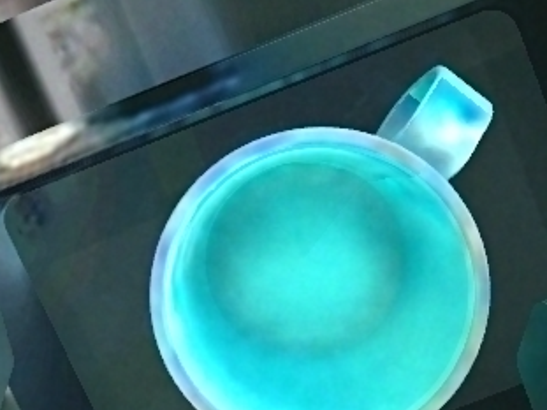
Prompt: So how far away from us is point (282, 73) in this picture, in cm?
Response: 14 centimetres

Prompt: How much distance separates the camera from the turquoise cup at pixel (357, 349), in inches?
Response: 7 inches

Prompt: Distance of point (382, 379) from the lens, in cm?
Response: 16 centimetres

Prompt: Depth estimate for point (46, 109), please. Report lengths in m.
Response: 0.14 metres

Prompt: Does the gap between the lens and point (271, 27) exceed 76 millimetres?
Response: yep

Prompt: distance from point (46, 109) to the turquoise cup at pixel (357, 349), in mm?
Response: 85 millimetres

